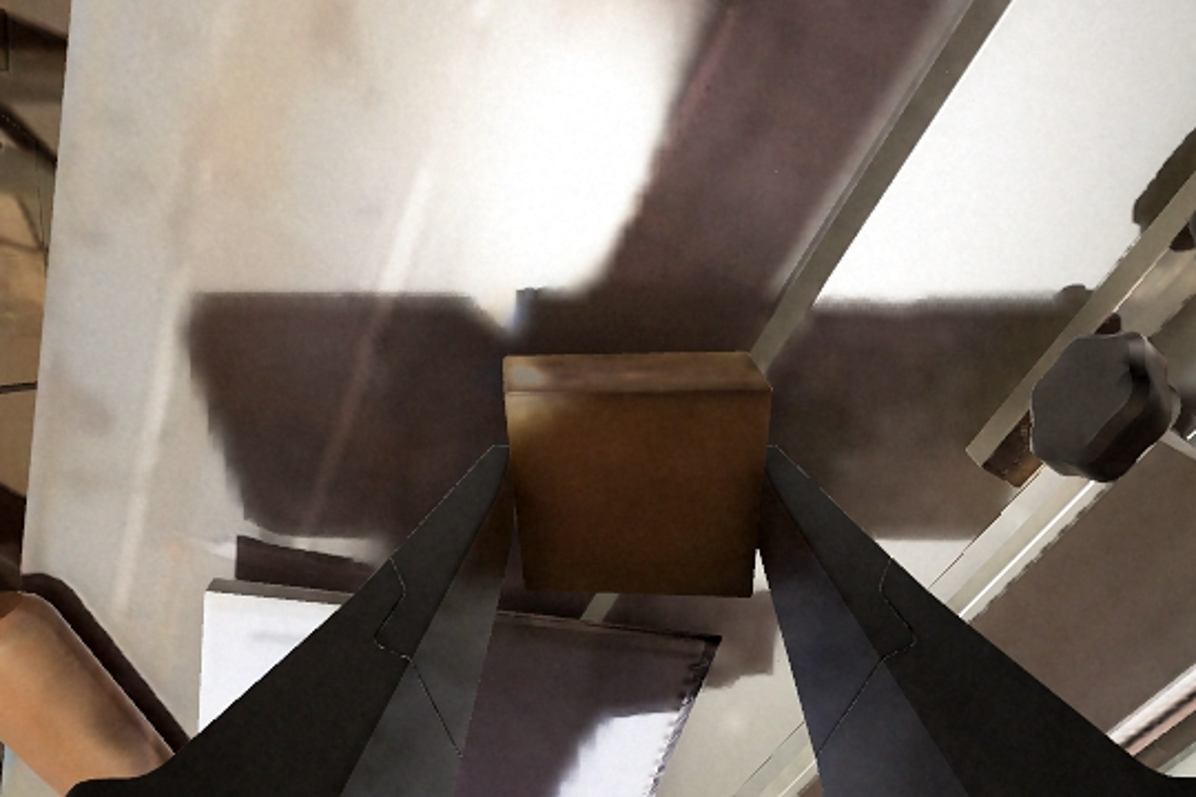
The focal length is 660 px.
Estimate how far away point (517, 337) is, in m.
0.15
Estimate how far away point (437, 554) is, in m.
0.10
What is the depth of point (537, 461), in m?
0.12
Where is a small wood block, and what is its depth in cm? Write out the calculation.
Pixel: (647, 441)
Edge pixels: (511, 474), (763, 474)
Span in the image = 763 − 511 = 252 px
Physical span ≈ 4.6 cm
Depth = focal length × physical span / span in the image = 660 × 4.6 / 252 = 12.0 cm
